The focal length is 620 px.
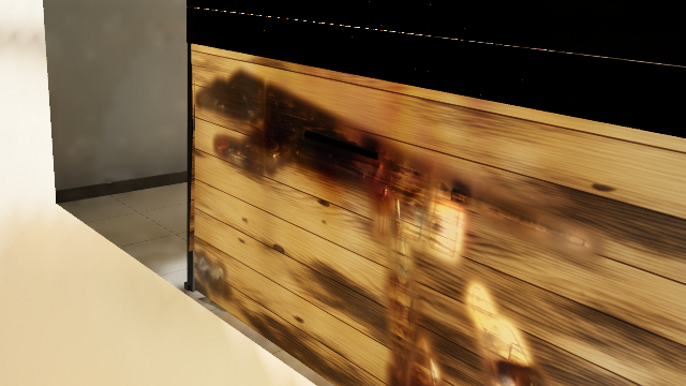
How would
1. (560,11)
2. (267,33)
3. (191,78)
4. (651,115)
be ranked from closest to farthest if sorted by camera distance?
(651,115) → (560,11) → (267,33) → (191,78)

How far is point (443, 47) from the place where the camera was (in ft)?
5.039

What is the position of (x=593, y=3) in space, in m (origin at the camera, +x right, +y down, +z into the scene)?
(0.512, -0.387, 1.261)

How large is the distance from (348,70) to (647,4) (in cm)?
82.0

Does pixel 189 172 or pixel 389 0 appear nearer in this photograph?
pixel 389 0

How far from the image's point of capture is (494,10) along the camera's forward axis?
4.659 ft

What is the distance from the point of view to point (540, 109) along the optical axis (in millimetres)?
1379

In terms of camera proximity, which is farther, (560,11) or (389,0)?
(389,0)

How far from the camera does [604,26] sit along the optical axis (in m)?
1.253

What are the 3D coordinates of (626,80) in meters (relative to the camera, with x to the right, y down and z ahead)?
(0.570, -0.225, 1.239)

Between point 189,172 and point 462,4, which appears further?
point 189,172

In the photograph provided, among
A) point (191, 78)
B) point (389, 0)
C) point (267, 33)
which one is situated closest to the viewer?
point (389, 0)

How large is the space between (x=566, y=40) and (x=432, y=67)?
0.356 m

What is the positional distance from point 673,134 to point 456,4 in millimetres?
583

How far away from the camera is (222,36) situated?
7.181ft

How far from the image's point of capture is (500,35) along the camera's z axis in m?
1.421

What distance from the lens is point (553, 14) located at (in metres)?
1.323

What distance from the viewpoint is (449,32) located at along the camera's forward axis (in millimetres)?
1516

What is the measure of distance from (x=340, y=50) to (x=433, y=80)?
34.6cm

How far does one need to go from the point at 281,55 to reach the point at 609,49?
1046 millimetres

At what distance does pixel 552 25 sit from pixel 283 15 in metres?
0.906

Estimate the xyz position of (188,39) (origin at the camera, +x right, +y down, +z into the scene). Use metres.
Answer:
(-0.590, -0.586, 2.347)

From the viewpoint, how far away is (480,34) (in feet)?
4.776
